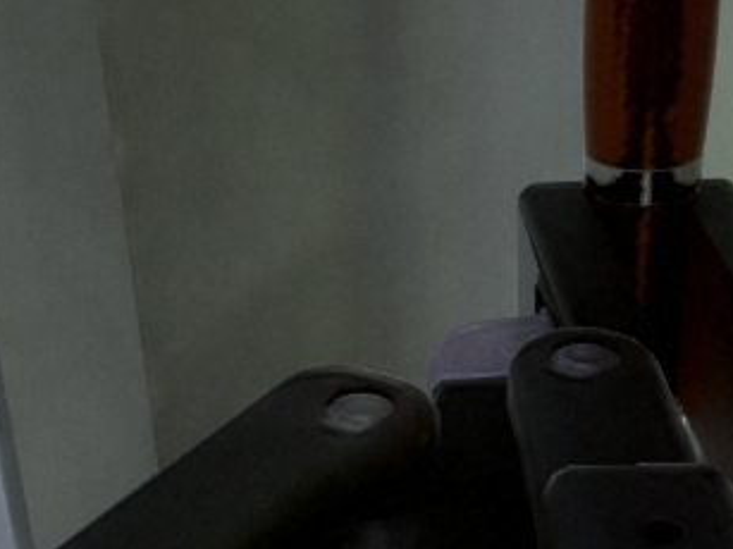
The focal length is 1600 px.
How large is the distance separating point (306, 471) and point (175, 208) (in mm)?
40

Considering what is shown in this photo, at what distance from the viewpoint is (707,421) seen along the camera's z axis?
0.157 metres

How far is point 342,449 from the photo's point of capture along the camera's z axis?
0.379ft

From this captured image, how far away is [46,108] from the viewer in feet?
0.452

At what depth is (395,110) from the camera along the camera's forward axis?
0.177 metres

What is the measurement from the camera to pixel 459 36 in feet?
0.611

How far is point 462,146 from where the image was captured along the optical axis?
7.60 inches

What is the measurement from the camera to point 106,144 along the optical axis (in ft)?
0.446

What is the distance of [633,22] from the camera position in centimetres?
14.9

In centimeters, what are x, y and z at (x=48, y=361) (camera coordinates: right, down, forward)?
(-3.0, 0.8, 15.4)

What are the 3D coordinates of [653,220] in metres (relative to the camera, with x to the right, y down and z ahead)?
(0.028, -0.005, 0.158)

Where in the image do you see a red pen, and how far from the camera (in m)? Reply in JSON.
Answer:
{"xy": [633, 99], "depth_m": 0.152}
